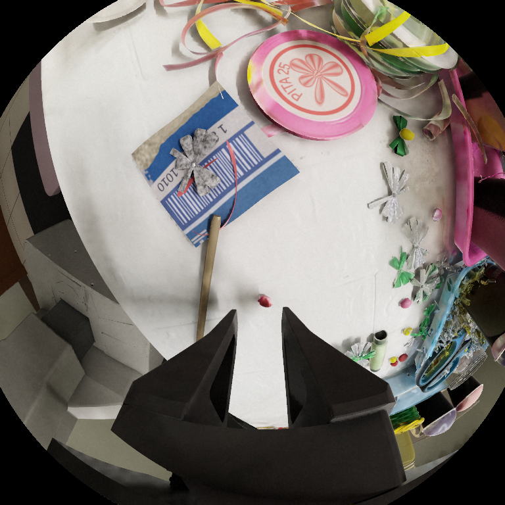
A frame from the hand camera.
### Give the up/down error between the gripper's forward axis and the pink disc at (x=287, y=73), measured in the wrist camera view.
up: 131 mm

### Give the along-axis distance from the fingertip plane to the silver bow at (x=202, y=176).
10 mm

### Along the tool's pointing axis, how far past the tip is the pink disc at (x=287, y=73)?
11 mm

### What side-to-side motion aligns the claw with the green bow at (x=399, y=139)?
right: 80 mm

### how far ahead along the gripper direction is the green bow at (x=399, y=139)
16 mm

